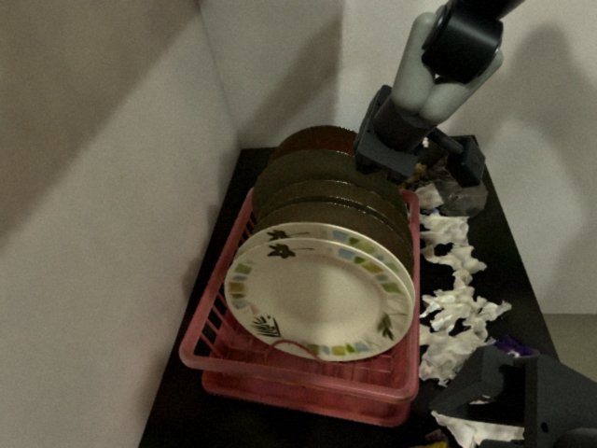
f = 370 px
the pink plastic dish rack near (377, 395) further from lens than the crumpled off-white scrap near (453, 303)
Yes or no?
No.
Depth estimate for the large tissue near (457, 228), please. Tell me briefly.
68.0 centimeters, roughly.
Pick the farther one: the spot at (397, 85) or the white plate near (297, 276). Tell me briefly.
Looks like the white plate near (297, 276).
